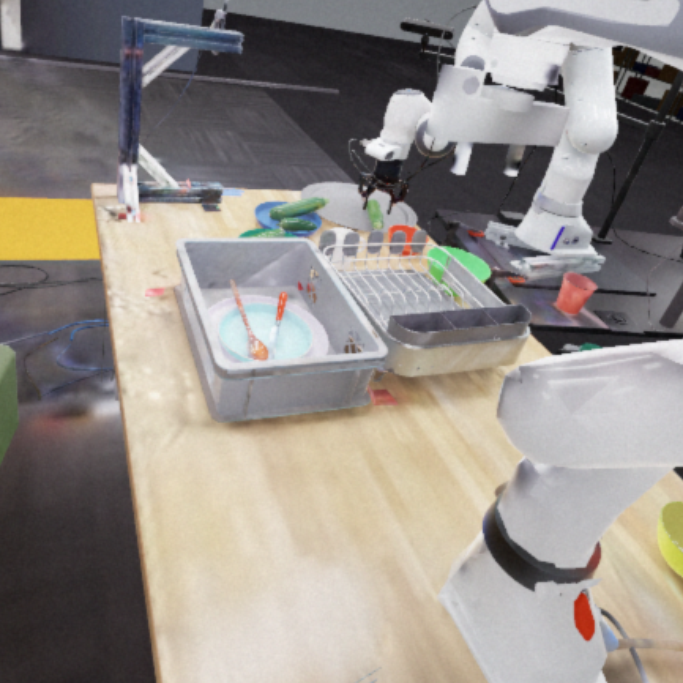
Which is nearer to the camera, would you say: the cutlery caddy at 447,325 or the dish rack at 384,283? cutlery caddy
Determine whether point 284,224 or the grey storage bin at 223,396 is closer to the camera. grey storage bin at 223,396
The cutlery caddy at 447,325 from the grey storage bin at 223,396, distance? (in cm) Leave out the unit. 41
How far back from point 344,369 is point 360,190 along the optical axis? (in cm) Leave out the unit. 66
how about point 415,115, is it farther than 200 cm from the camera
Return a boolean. False
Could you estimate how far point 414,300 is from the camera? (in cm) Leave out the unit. 133
